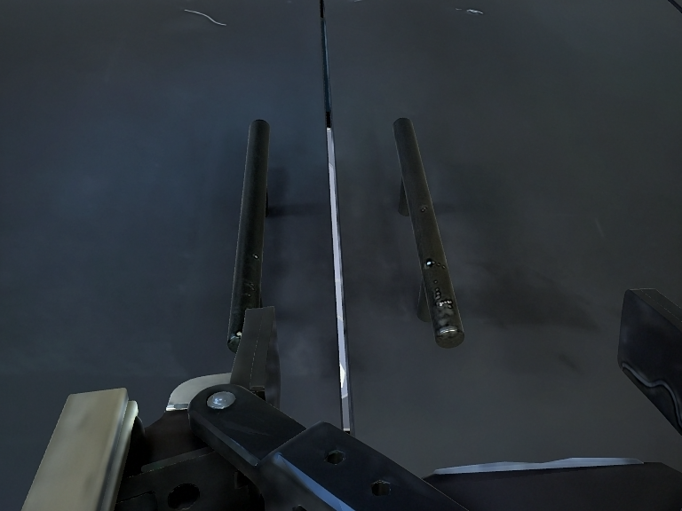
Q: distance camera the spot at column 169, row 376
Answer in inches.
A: 10.6 in
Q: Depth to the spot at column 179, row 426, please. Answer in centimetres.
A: 11.5 cm
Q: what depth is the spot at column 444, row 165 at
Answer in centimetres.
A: 38.5 cm
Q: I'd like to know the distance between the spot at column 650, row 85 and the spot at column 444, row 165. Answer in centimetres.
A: 18.9 cm
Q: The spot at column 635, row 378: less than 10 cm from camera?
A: No
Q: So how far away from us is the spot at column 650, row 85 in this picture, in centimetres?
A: 46.2 cm
